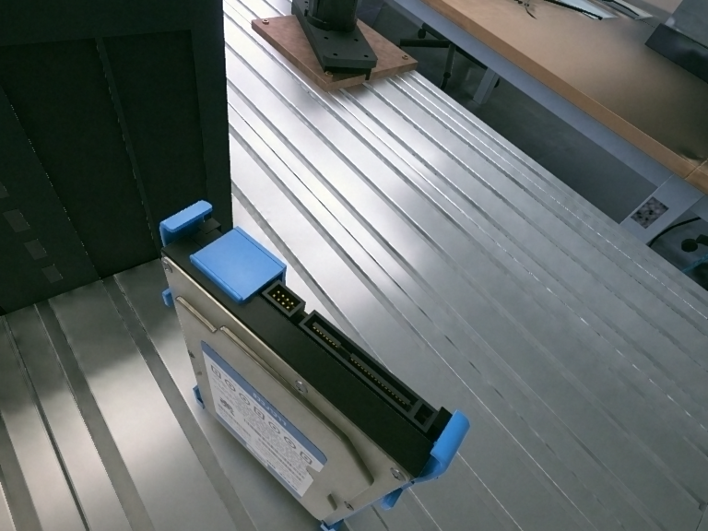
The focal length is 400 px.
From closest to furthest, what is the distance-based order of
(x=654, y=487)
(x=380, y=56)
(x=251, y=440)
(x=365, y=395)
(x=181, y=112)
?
(x=365, y=395), (x=251, y=440), (x=181, y=112), (x=654, y=487), (x=380, y=56)

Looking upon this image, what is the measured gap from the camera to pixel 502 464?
25.6cm

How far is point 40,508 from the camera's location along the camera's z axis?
197 millimetres

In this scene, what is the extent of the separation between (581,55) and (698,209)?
0.38m

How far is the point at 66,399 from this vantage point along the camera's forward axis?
22.8cm

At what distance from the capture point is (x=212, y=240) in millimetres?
133

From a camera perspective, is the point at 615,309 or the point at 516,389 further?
the point at 615,309

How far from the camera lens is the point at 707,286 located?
98.3 cm

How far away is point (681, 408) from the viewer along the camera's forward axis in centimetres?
31.2

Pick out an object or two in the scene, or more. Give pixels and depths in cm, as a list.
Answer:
- hard disk (294, 385): 11.7 cm

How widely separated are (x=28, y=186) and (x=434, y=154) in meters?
0.37

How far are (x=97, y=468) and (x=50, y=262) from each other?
0.12m

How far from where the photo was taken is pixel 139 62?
192 mm

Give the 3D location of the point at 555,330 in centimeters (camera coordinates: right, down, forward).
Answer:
(16.9, 5.4, 33.2)

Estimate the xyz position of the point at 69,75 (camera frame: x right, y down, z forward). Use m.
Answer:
(-0.128, -0.086, 0.178)

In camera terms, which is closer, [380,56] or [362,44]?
[362,44]

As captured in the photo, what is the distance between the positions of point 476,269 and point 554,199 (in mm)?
167

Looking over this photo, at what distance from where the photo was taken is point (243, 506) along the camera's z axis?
0.705 feet
